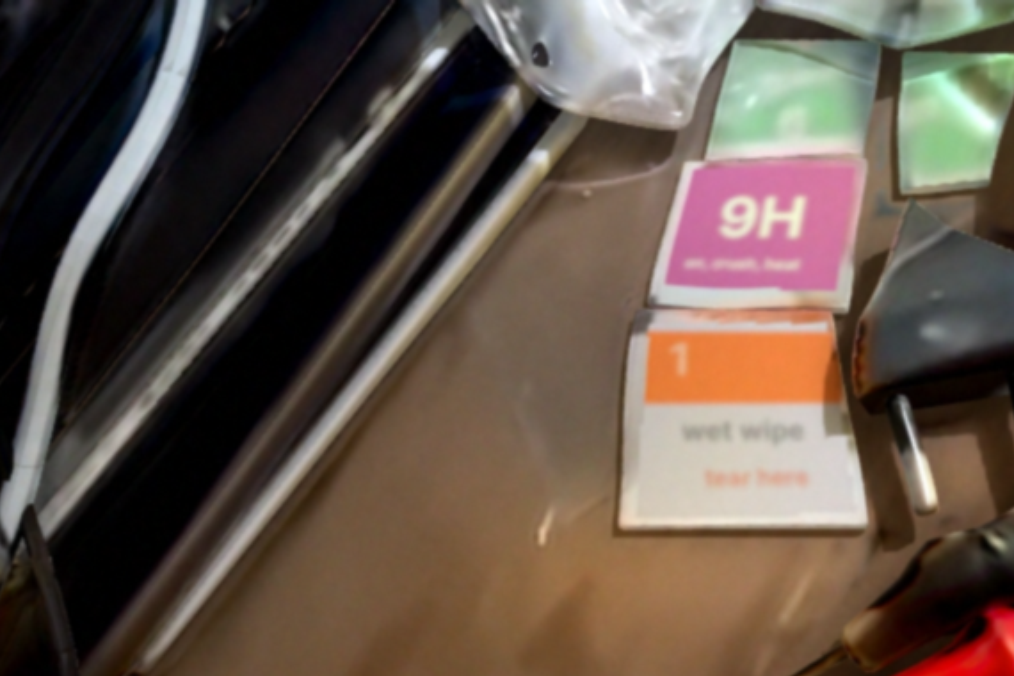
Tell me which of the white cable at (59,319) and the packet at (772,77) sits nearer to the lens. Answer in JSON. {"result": "white cable"}
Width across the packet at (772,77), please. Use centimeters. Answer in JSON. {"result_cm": 3.2}
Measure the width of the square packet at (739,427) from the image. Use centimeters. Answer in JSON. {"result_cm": 4.0}
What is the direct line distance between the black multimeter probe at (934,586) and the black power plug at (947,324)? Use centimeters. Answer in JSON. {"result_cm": 3.9}
